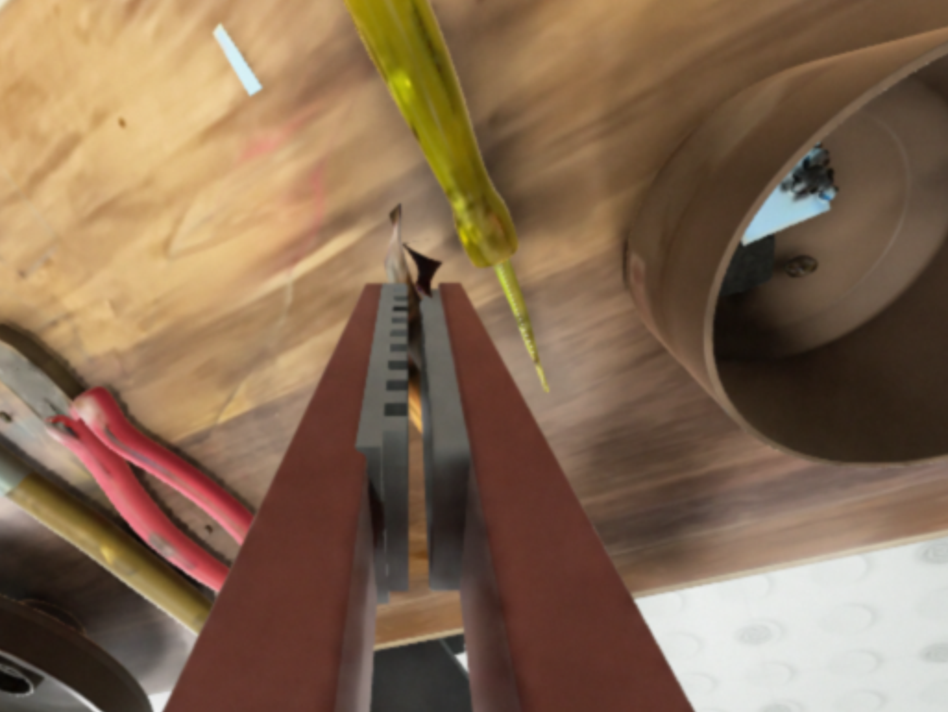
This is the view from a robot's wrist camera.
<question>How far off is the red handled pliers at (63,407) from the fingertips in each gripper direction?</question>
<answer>16.1 cm left; 8.1 cm down; 9.8 cm forward.</answer>
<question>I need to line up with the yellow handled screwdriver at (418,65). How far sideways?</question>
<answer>0.2 cm right.</answer>
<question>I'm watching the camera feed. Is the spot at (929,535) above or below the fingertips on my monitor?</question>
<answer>Below.</answer>
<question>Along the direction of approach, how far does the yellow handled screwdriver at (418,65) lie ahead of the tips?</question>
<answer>About 7.4 cm.</answer>
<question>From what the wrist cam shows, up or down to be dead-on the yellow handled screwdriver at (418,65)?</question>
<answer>Up.</answer>
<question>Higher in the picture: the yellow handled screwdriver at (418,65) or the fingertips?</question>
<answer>The yellow handled screwdriver at (418,65).</answer>
